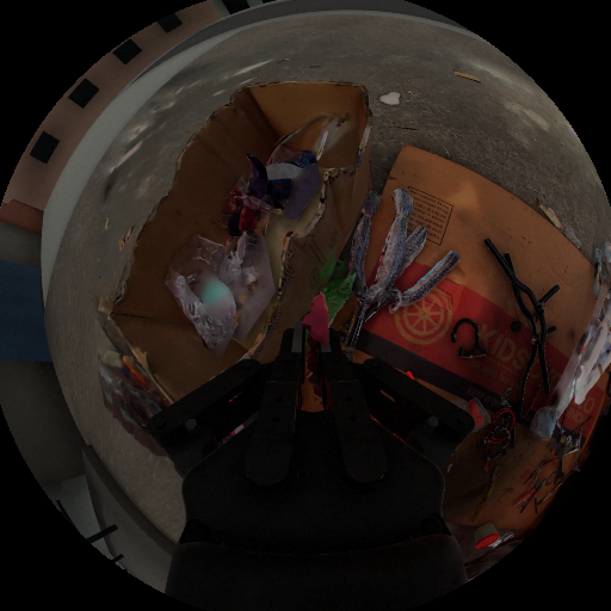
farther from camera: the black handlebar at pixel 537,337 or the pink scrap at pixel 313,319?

The black handlebar

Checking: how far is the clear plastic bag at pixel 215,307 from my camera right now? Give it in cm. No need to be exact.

About 44 centimeters

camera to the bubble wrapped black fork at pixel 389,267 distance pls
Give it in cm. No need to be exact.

About 52 centimeters

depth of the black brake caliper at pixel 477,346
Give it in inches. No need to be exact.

About 19 inches

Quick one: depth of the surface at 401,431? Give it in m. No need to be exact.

About 0.08 meters

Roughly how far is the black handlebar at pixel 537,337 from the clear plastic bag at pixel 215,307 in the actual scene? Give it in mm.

About 853 millimeters

